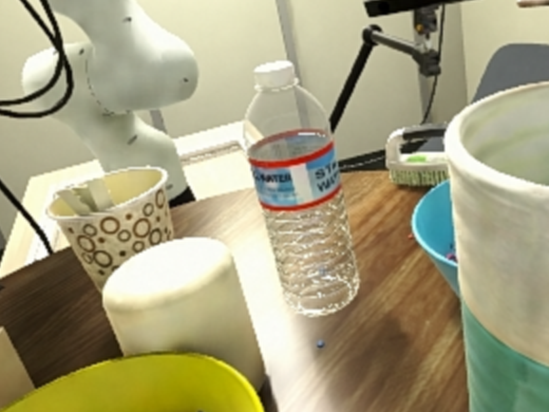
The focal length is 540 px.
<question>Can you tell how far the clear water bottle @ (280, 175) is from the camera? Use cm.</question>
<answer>38.3</answer>
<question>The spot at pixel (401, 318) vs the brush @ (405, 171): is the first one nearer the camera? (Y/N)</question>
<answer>Y</answer>
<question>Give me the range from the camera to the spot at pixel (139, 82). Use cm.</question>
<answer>79.5</answer>
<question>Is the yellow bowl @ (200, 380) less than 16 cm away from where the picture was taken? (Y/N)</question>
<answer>N</answer>
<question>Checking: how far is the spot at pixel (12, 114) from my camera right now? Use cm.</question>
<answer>45.3</answer>
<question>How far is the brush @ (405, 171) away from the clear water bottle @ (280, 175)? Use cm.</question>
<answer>27.6</answer>
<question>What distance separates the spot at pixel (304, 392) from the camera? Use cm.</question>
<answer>37.5</answer>
